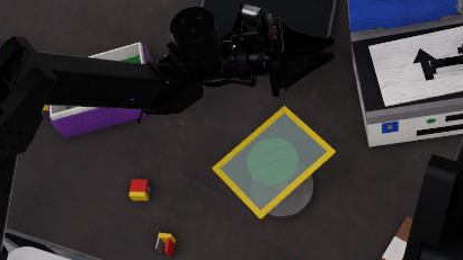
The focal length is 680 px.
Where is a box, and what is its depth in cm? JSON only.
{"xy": [413, 8], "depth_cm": 97.4}
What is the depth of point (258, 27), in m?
1.013
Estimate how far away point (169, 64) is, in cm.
97.1
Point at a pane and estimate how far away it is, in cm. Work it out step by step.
Pixel: (249, 172)
Endpoints: (236, 193), (309, 128)
Span in the image = √((309 - 236)² + (193 - 128)²) = 98 px
Physical span ≈ 13.9 cm
Distance from the camera = focal length · physical span / span in the image = 680 · 13.9 / 98 = 96.4 cm
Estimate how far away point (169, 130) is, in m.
1.133
